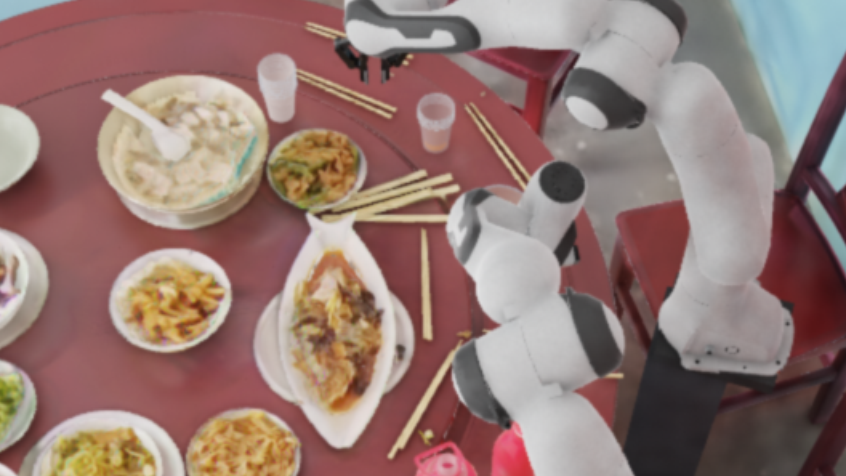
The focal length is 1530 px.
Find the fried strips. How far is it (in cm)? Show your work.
Location: (146, 302)
Opposite edges: (122, 285), (214, 322)
Apparent size = sqrt((214 - 122)**2 + (322 - 285)**2) = 99 px
Real size ~ 17.0 cm
Depth = focal length * real size / apparent size = 1530 * 17.0 / 99 = 262.7 cm
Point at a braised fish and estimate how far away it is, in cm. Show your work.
Location: (340, 358)
Opposite edges: (288, 330), (382, 330)
Apparent size = 382 - 288 = 94 px
Real size ~ 15.8 cm
Depth = focal length * real size / apparent size = 1530 * 15.8 / 94 = 257.2 cm
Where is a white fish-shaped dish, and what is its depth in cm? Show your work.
Location: (332, 431)
Opposite edges: (278, 329), (395, 329)
Apparent size = 395 - 278 = 117 px
Real size ~ 19.5 cm
Depth = focal length * real size / apparent size = 1530 * 19.5 / 117 = 255.0 cm
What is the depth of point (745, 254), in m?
2.22
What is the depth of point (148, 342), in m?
2.52
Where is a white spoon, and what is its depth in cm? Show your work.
Location: (175, 148)
Opposite edges: (121, 96), (183, 155)
Apparent size = sqrt((183 - 121)**2 + (155 - 96)**2) = 86 px
Real size ~ 15.9 cm
Depth = focal length * real size / apparent size = 1530 * 15.9 / 86 = 282.9 cm
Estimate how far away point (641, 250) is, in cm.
310.2
